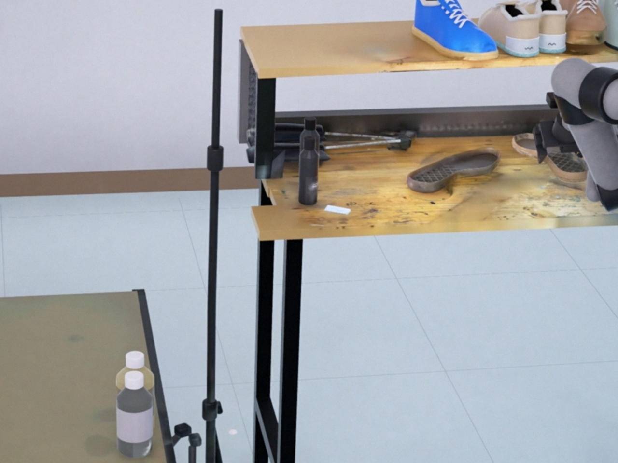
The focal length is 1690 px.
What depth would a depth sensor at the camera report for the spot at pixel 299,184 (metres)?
3.52 m
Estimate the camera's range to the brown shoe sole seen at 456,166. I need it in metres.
3.74 m
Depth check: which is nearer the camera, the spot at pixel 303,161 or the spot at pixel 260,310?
the spot at pixel 303,161
